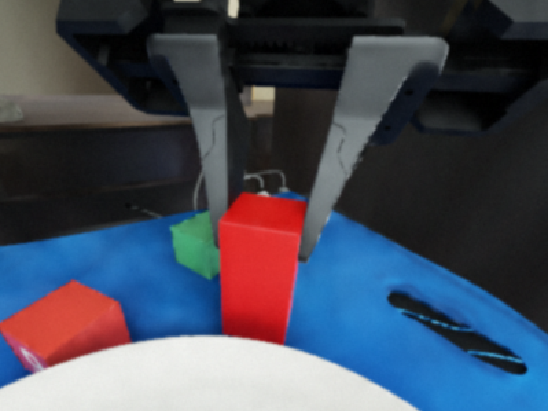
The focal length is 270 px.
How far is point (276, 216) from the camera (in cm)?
10.1
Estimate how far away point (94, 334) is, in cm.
10.7
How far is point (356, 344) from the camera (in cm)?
13.3
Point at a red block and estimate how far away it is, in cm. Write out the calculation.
Position in the image: (247, 283)
Endpoints: (219, 261), (296, 273)
Apparent span = √((296 - 219)² + (273 - 261)²) = 78 px
True span ≈ 3.0 cm
Distance = focal length · true span / apparent span = 270 · 3.0 / 78 = 10.4 cm
